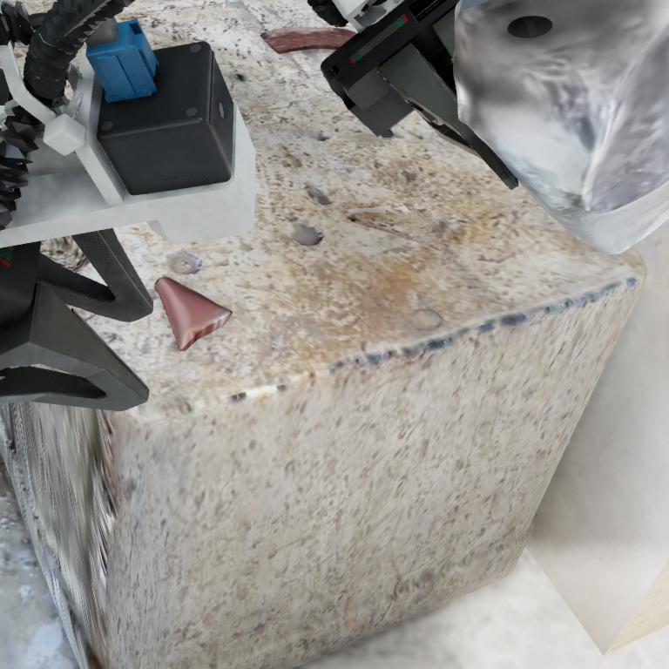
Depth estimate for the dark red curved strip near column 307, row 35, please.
92.8 cm
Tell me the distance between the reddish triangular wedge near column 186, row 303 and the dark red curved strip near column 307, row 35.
37.5 cm
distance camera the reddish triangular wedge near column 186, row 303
65.7 cm
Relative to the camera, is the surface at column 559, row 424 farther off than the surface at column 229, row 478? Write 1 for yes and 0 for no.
1
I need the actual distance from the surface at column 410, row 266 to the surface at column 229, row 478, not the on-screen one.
19.5 cm
